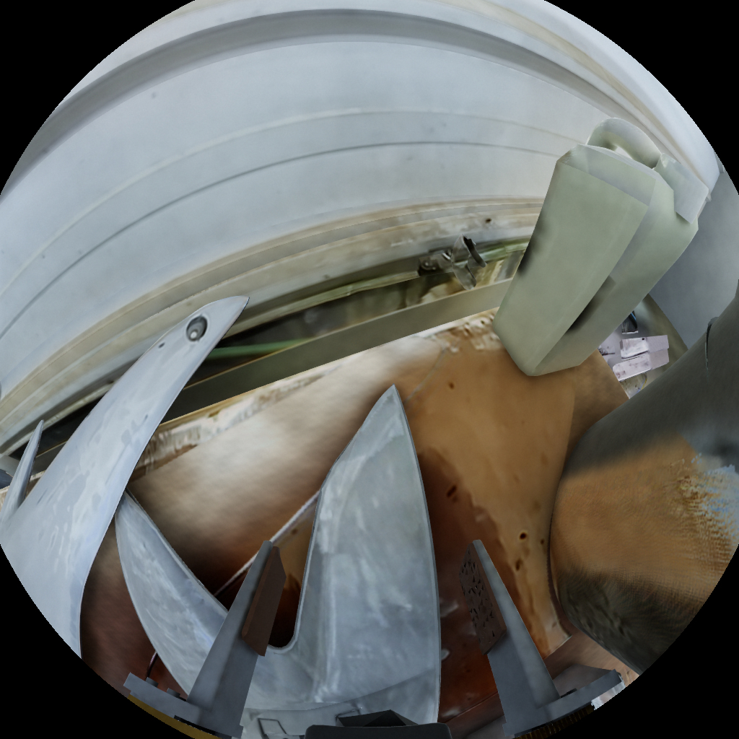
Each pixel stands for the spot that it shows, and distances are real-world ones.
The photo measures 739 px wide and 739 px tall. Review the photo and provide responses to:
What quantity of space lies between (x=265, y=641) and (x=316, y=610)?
0.171 feet

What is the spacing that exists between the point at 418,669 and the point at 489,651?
6.7 centimetres

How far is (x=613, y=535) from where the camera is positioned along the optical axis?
90 mm

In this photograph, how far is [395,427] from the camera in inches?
7.29

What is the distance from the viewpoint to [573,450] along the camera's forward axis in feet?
0.624

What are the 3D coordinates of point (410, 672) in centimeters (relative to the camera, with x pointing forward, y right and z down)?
(8.8, 2.3, 16.7)

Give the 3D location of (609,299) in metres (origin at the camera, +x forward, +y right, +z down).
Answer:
(0.132, 0.156, -0.045)

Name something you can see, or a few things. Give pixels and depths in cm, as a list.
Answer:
- plastic jug (586, 252): 12.2 cm
- long grey motorcycle panel (92, 455): 14.1 cm

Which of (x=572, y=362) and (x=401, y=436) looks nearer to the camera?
(x=401, y=436)

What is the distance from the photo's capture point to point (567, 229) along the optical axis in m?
0.129

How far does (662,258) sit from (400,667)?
0.942 ft

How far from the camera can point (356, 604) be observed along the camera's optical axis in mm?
113

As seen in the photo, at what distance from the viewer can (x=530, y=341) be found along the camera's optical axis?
204 mm

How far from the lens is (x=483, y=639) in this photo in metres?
0.065

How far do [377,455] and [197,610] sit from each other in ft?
0.519

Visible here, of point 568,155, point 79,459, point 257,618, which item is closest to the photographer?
point 257,618

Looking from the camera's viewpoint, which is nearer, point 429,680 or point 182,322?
point 429,680

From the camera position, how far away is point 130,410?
156mm
